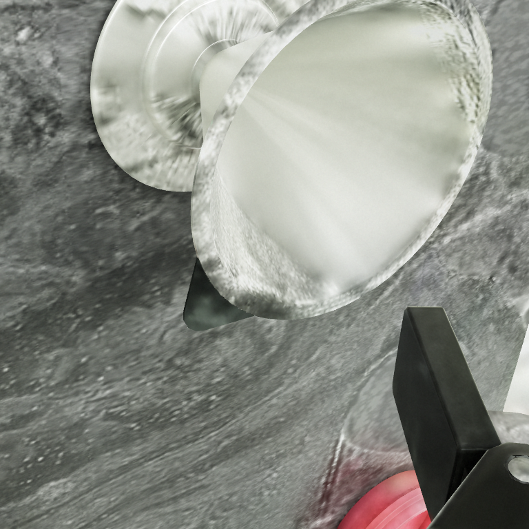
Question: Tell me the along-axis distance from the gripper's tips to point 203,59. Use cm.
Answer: 14.2 cm

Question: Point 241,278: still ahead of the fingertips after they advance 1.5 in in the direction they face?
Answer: yep

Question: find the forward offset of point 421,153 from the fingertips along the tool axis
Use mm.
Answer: 115 mm

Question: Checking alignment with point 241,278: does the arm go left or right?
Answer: right

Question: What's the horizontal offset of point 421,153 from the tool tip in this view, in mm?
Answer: right by 79 mm

